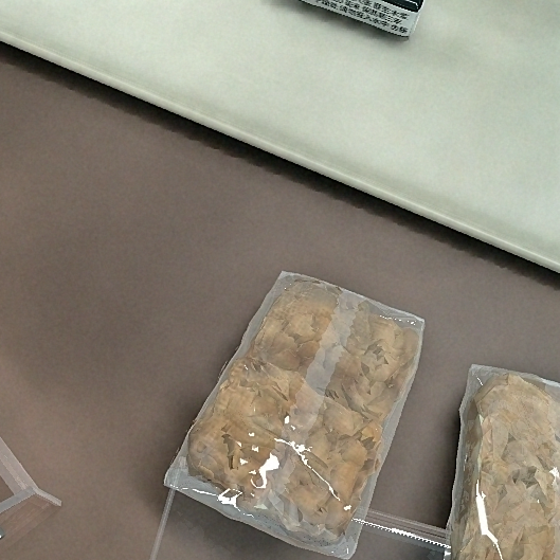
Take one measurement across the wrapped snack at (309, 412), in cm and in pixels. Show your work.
Physical size ≈ 6.6 cm
Opposite edges: (218, 378), (390, 443)
Size in pixels = sqrt((390 - 218)^2 + (443 - 378)^2) = 184 px
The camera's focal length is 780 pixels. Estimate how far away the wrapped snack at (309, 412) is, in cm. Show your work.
Distance from the camera = focal length * physical size / size in pixels = 780 * 6.6 / 184 = 28.0 cm
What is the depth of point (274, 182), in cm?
36.1
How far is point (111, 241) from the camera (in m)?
0.349
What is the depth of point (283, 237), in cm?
35.4
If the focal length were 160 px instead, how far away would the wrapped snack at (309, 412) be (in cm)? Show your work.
Distance from the camera = focal length * physical size / size in pixels = 160 * 6.6 / 184 = 5.7 cm
